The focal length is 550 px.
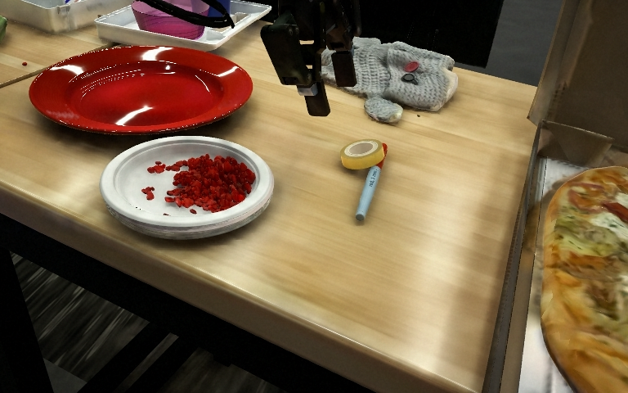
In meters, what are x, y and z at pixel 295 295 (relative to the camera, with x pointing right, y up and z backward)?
(-0.014, -0.077, -0.423)

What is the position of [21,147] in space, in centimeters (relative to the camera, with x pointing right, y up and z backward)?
(-30.6, 5.1, -57.1)

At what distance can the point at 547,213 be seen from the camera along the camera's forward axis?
1.715 feet

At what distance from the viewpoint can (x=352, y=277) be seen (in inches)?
17.50

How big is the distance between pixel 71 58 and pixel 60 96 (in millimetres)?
96

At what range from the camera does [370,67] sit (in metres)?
0.77

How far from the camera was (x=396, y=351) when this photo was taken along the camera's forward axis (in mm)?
385

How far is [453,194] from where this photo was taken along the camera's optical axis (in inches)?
22.00

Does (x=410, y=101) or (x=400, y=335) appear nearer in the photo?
(x=400, y=335)

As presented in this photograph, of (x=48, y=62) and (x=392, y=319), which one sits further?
(x=48, y=62)

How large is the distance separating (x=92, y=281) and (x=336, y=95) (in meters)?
0.39

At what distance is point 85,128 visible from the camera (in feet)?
1.84

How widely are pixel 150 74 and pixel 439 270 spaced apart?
48.9 cm

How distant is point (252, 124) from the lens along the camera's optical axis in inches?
25.73

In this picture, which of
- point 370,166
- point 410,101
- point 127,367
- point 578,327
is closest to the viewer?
point 578,327

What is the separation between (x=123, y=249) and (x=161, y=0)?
20.7cm

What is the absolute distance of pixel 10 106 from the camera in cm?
64.5
